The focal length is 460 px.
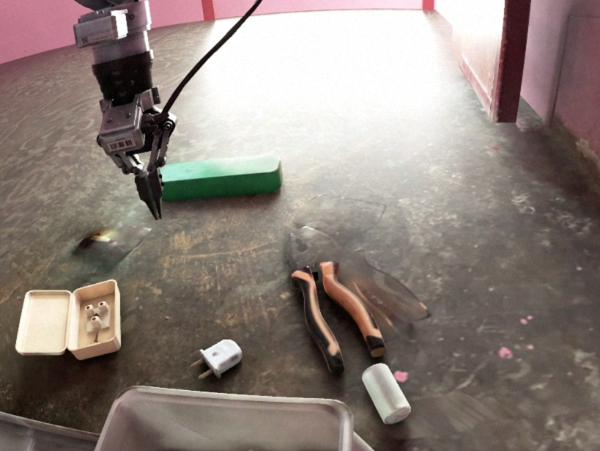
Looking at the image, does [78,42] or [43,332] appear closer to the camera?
[78,42]

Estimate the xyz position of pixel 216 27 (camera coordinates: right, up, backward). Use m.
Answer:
(-0.346, 0.804, -1.749)

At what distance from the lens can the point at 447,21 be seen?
1.617m

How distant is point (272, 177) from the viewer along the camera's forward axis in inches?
27.10

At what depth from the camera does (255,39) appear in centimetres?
149.9

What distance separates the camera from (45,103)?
125.7 cm

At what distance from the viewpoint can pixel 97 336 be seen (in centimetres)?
48.0

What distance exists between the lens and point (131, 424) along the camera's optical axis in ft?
1.094

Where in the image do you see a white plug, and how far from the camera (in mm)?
(223, 356), 448 mm

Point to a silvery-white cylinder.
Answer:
(386,398)

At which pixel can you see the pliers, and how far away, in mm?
[317,326], 460 mm

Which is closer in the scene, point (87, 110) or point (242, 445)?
point (242, 445)

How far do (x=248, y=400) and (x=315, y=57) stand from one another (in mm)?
1127

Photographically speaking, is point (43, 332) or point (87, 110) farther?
point (87, 110)

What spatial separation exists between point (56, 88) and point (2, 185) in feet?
2.191

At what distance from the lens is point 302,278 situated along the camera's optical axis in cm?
51.5

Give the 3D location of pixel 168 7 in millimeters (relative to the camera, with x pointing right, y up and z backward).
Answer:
(-604, 984, -1884)

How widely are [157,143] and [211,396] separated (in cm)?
28.7

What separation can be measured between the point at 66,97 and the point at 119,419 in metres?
1.234

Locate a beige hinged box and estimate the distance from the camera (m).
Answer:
[47, 331], 0.469 m

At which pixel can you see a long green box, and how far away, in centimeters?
(258, 174), 68.5 centimeters

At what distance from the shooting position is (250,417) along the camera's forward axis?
1.086 ft
